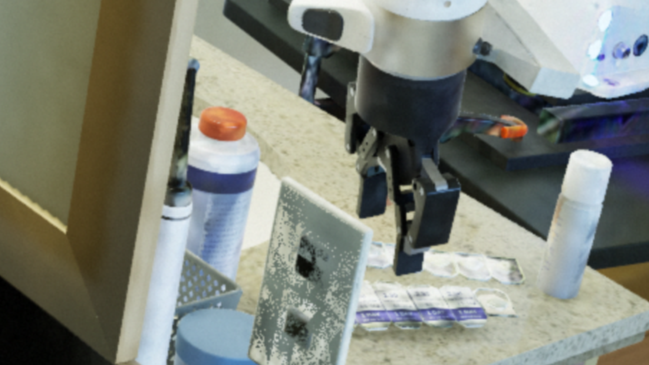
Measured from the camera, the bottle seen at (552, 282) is 1.6 m away.
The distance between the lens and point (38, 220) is 1.3 m.
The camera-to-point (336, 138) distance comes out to 1.8 m.
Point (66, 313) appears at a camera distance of 1.3 m.
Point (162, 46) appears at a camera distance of 1.2 m.
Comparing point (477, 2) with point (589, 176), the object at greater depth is point (589, 176).
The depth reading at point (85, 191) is 1.2 m.
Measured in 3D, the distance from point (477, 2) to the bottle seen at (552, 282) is 0.4 m.
